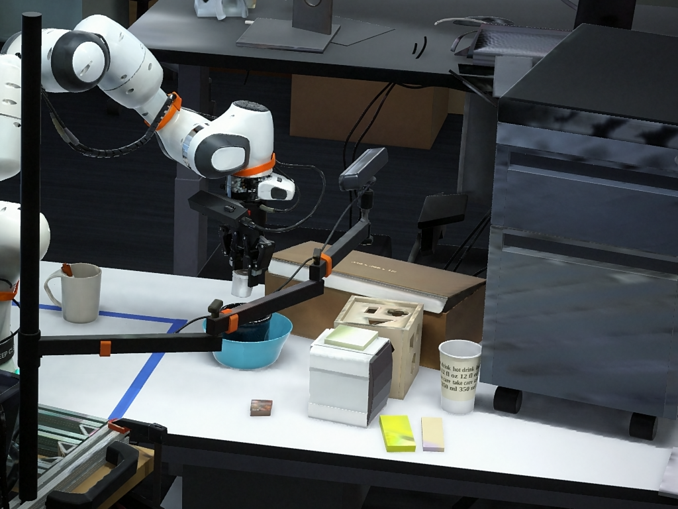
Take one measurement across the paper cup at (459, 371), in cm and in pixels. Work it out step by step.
Actual size ≈ 13.9 cm
Edge pixels: (459, 340), (459, 414)
Size in pixels = 414 - 340 = 74 px
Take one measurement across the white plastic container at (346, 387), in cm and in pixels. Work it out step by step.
Actual size ≈ 14.2 cm
Edge pixels: (340, 423), (353, 349)
Size in pixels = √((353 - 340)² + (423 - 349)²) = 75 px
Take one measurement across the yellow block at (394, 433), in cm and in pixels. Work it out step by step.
Actual size ≈ 5.7 cm
Edge pixels: (382, 437), (411, 430)
Size in pixels = √((411 - 382)² + (437 - 430)²) = 30 px
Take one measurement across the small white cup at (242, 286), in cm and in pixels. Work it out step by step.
Actual size ≈ 5.7 cm
Edge pixels: (242, 269), (242, 297)
Size in pixels = 297 - 269 = 28 px
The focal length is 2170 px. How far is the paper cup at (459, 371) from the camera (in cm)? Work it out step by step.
Depth = focal length × actual size / size in pixels = 2170 × 13.9 / 74 = 407.6 cm
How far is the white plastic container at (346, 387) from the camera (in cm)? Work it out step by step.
Depth = focal length × actual size / size in pixels = 2170 × 14.2 / 75 = 410.9 cm
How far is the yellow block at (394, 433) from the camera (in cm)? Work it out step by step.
Depth = focal length × actual size / size in pixels = 2170 × 5.7 / 30 = 412.3 cm
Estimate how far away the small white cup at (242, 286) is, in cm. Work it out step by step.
Depth = focal length × actual size / size in pixels = 2170 × 5.7 / 28 = 441.8 cm
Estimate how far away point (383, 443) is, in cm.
390.2
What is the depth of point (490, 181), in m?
5.379
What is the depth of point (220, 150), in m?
3.972
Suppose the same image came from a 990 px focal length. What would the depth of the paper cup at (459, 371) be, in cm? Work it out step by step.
Depth = focal length × actual size / size in pixels = 990 × 13.9 / 74 = 186.0 cm
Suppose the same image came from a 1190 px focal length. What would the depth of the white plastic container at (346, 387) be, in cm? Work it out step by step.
Depth = focal length × actual size / size in pixels = 1190 × 14.2 / 75 = 225.3 cm
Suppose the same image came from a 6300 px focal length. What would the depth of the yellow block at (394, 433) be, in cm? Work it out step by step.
Depth = focal length × actual size / size in pixels = 6300 × 5.7 / 30 = 1197.0 cm
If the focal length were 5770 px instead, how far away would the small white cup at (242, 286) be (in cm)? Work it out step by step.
Depth = focal length × actual size / size in pixels = 5770 × 5.7 / 28 = 1174.6 cm
